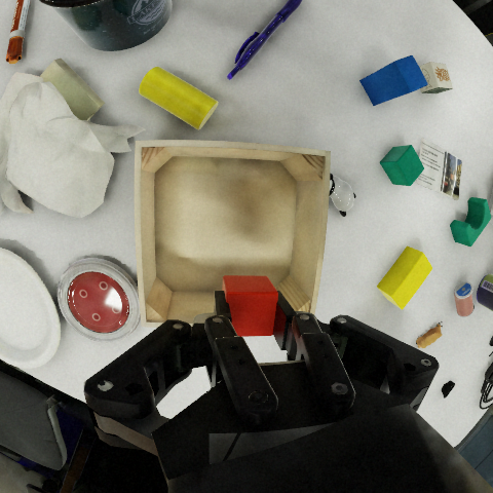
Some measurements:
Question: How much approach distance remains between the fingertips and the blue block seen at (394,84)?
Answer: 36mm

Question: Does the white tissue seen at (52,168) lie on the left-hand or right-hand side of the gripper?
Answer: Left

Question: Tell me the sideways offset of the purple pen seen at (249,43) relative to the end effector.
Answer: 14mm right

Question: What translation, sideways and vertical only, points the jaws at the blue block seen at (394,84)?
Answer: 138mm right, 172mm up

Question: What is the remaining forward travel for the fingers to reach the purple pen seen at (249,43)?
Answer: 77mm

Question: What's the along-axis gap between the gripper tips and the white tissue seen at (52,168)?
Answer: 48mm

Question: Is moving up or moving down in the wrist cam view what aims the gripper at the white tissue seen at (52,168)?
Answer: Up

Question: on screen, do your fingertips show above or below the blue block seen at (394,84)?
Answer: Below

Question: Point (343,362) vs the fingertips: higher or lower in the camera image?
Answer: Lower

